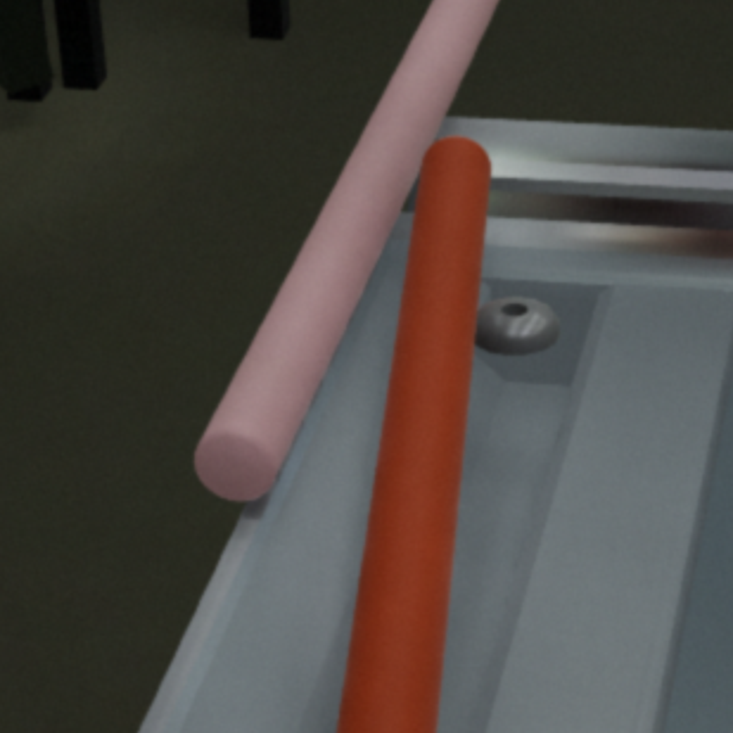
how far away is the orange-red rod near (371, 729) from the camera in this shot
A: 5 inches
B: 8 inches
B: 8 inches

How far is the spot at pixel (432, 110) from me, looking through this camera?
A: 7 inches
B: 13 inches
B: 13 inches

Looking at this photo, is the spot at pixel (371, 153) or the spot at pixel (425, 563) farther from where the picture was taken?
A: the spot at pixel (425, 563)
B: the spot at pixel (371, 153)
B: the spot at pixel (371, 153)

Is the separation between the spot at pixel (468, 145) and the camera under 20 inches?
A: Yes
B: No
A: Yes

Based on this photo, what's the distance between the spot at pixel (425, 563) and the orange-red rod near (371, 729)?
A: 1 inch
B: 2 inches
A: 1 inch

I need to know which is nearer the camera, the spot at pixel (425, 515) or the spot at pixel (466, 221).
A: the spot at pixel (425, 515)
B: the spot at pixel (466, 221)
A: the spot at pixel (425, 515)

Guess how far the spot at pixel (406, 461) is from the lens.
A: 5 inches
B: 9 inches
B: 9 inches

